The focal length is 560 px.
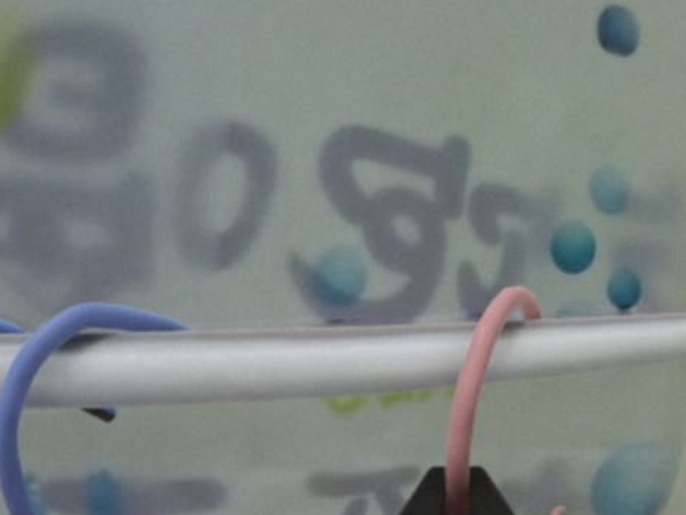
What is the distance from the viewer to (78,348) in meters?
0.08

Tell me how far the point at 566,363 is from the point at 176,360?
7.3cm

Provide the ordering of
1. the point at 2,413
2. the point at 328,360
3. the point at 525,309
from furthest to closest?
1. the point at 525,309
2. the point at 328,360
3. the point at 2,413

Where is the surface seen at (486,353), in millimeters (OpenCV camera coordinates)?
(24, 16, 93)

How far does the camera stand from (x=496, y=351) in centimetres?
9.9

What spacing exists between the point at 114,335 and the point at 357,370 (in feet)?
0.13

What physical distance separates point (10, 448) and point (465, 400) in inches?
2.87

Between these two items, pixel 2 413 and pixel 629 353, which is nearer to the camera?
pixel 2 413

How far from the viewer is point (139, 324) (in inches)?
3.62

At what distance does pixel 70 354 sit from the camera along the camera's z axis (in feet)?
0.27

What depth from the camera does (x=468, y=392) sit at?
0.295 feet

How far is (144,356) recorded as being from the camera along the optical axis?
84 mm

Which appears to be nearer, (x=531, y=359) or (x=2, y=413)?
(x=2, y=413)

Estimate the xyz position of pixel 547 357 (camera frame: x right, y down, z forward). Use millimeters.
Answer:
(39, 19, 102)

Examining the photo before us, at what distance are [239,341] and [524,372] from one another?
5.4 cm

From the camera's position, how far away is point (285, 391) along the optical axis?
0.09 metres

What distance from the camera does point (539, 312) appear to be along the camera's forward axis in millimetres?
120

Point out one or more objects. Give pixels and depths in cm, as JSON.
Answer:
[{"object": "clothes rack", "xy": [560, 351], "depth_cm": 10.3}]
